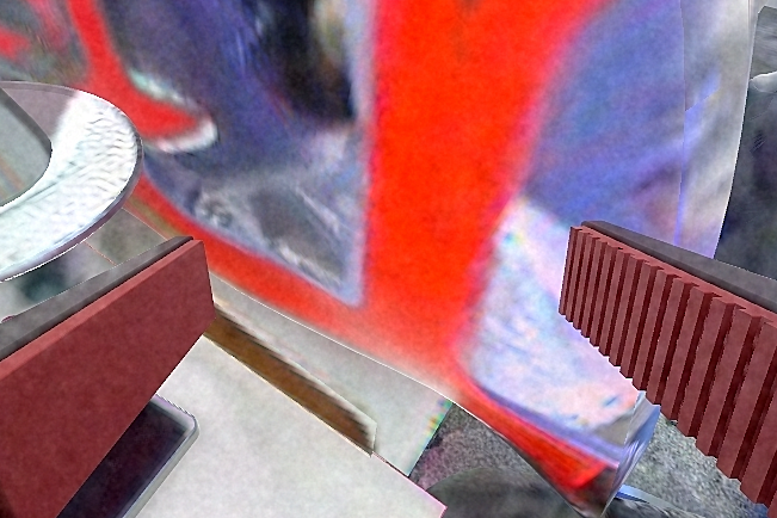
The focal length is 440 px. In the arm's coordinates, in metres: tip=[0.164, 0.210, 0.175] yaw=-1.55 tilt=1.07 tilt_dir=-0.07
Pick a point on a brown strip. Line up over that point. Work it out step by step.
Brown strip: at (347, 420)
Spot straight below the gripper: (326, 492)
Offset right in the image ~ 0.013 m
Offset up in the image ~ 0.051 m
Image right, in the arm's axes = (cos(yaw), sin(yaw)) = (cos(-1.55), sin(-1.55)) = (0.021, -1.000)
Image up, in the arm's axes = (-sin(yaw), cos(yaw)) = (1.000, 0.021)
Move = offset right * image right + offset up * image up = 0.013 * (0.021, -1.000) + 0.051 * (1.000, 0.021) = (0.051, -0.012) m
New position = tip + move = (0.164, 0.210) + (0.051, -0.012) = (0.215, 0.198) m
Distance to move = sqrt(0.051**2 + (-0.012)**2) = 0.052 m
Already lined up (within 0.02 m)? 0.052 >= 0.02, so no
